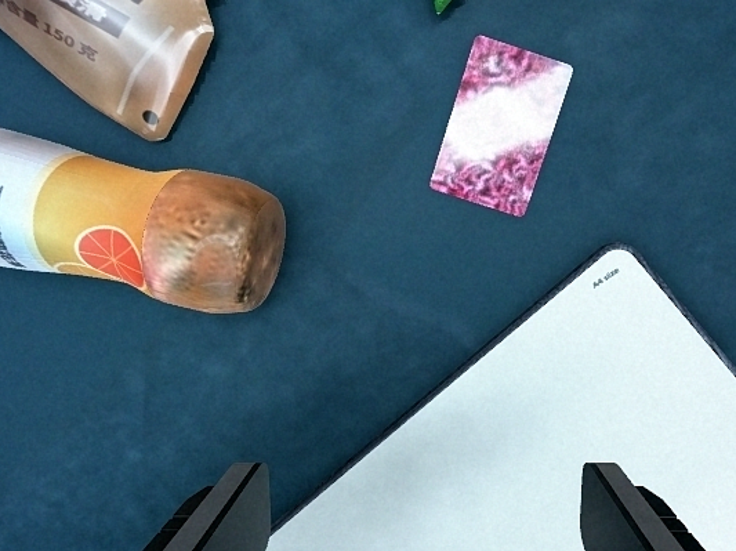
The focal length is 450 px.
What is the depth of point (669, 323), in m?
0.256
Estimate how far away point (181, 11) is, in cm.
22.9
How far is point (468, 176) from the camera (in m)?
0.250
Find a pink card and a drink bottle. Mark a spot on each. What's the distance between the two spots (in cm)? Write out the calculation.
Pink card: at (517, 93), depth ≈ 24.4 cm
Drink bottle: at (93, 229), depth ≈ 19.6 cm
Difference in the image plane ≈ 20.9 cm
Depth difference = 24.4 − 19.6 = 4.8 cm
Straight-line distance = √(difference in the image plane² + depth difference²) = √(20.9² + 4.8²) = 21.4 cm
